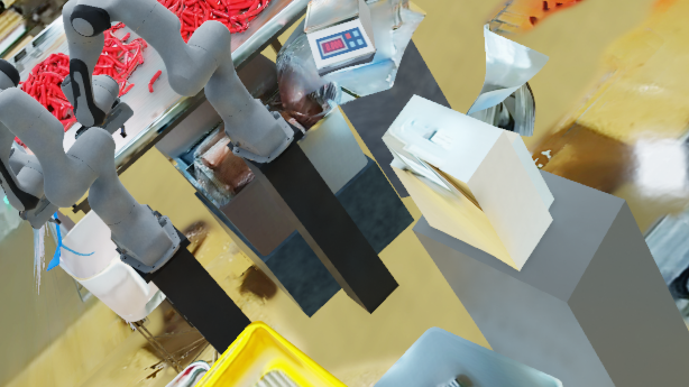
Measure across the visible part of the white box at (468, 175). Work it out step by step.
Physical span ≈ 46.1 cm
Opposite edges: (385, 133), (552, 219)
Span in pixels = √((552 − 385)² + (219 − 133)²) = 188 px
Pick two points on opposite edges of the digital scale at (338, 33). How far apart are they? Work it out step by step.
Physical span ≈ 22.0 cm
Opposite edges: (307, 37), (370, 16)
Span in pixels = √((370 − 307)² + (37 − 16)²) = 66 px
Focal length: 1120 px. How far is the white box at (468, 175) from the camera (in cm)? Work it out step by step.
Distance from the camera = focal length × physical span ÷ span in pixels = 1120 × 46.1 ÷ 188 = 274.6 cm
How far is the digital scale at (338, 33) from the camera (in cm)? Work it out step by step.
Distance from the camera = focal length × physical span ÷ span in pixels = 1120 × 22.0 ÷ 66 = 373.3 cm
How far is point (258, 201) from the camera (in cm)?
365.2
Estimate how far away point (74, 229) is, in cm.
368.2
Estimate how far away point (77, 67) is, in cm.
331.5
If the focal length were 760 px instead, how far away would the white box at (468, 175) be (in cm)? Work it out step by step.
Distance from the camera = focal length × physical span ÷ span in pixels = 760 × 46.1 ÷ 188 = 186.4 cm
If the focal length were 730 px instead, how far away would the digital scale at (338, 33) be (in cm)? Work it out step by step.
Distance from the camera = focal length × physical span ÷ span in pixels = 730 × 22.0 ÷ 66 = 243.3 cm
